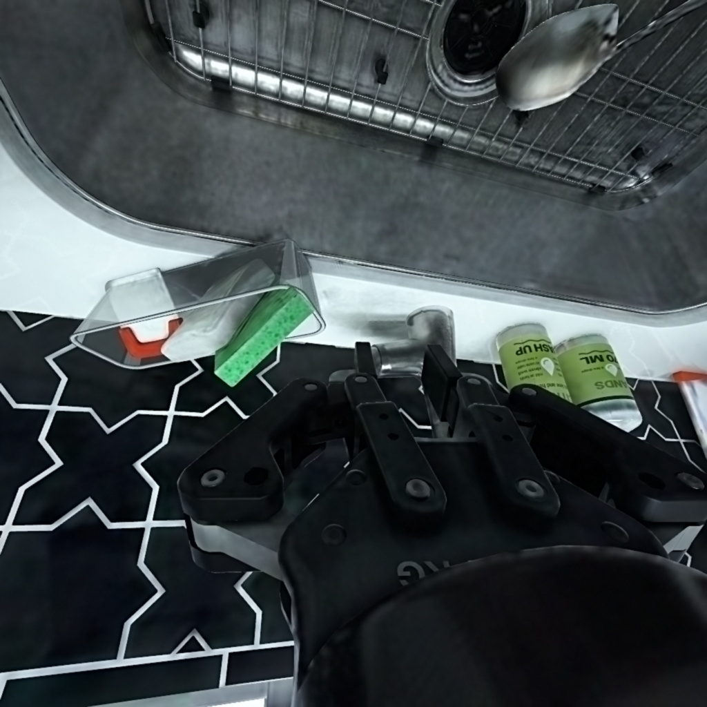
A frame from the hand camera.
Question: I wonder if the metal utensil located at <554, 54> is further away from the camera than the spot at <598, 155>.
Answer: no

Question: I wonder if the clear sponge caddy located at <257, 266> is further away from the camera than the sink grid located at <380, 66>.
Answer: no

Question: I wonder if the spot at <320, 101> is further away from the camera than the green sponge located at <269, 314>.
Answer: yes

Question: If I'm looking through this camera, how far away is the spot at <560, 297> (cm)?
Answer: I'd estimate 41.7 centimeters.

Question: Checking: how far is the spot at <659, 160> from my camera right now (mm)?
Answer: Around 483 millimeters.

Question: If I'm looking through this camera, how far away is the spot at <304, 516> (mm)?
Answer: I'd estimate 75 millimeters.

